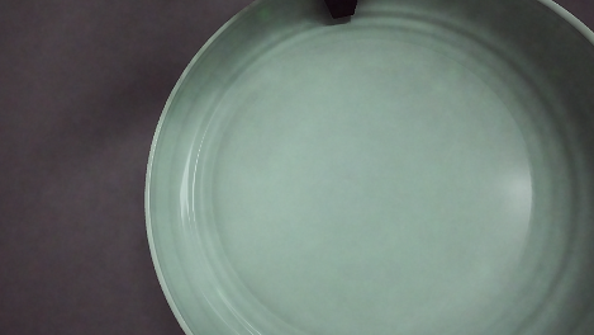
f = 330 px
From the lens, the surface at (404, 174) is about 0.158 m away.
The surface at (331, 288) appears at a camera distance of 0.157 m.
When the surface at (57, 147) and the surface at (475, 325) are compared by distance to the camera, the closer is the surface at (475, 325).
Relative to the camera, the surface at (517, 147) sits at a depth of 0.149 m.
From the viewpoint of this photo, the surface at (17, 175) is 0.355 m away.
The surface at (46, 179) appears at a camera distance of 0.342 m.
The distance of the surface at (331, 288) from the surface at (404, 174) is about 0.062 m.
